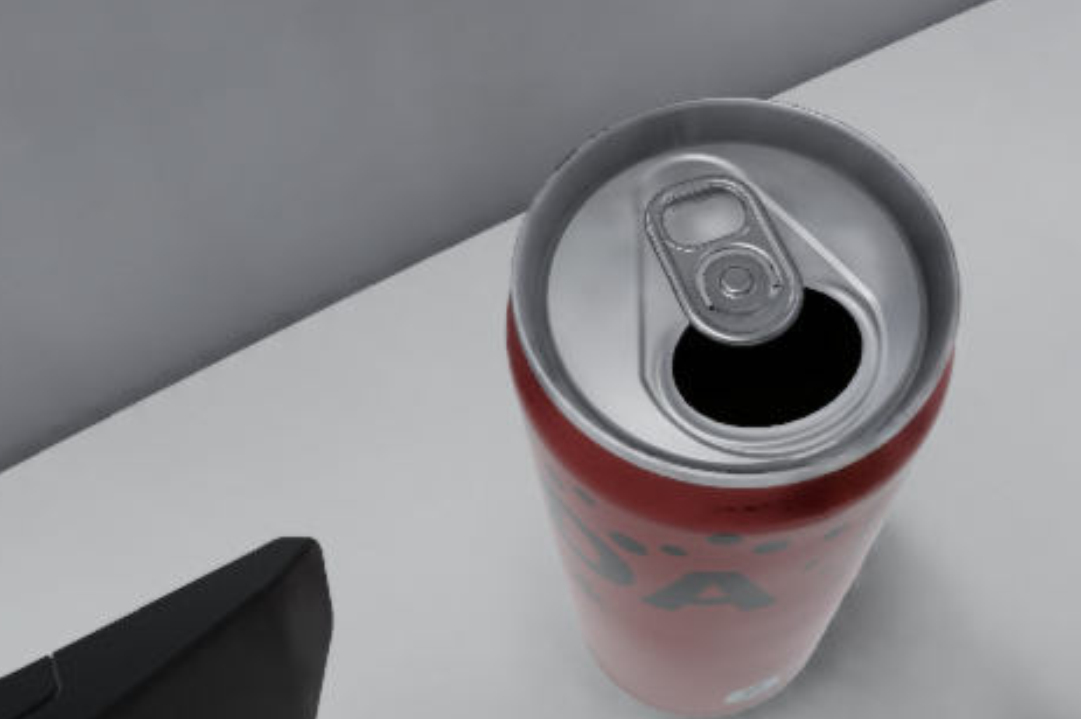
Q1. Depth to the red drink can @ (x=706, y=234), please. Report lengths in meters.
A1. 0.138 m

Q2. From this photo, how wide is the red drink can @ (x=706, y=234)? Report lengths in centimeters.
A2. 5.2 cm

